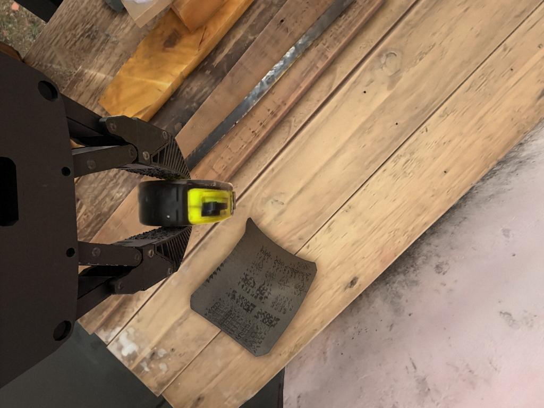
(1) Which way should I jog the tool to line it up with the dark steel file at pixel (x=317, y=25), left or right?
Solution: right
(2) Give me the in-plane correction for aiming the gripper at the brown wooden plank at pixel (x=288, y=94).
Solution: right: 0.090 metres; up: 0.120 metres
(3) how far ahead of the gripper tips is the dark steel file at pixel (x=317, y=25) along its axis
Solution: about 0.065 metres
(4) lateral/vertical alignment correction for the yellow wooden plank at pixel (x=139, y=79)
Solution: left: 0.090 metres; up: 0.145 metres
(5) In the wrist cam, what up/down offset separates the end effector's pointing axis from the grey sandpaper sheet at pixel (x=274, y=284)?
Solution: down: 0.107 metres
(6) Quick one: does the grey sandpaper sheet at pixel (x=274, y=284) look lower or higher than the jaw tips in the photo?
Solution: lower
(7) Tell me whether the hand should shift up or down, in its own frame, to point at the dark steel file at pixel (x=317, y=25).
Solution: up
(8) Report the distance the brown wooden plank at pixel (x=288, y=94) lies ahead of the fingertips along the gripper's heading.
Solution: about 0.069 metres
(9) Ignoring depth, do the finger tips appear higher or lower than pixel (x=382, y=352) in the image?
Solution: higher
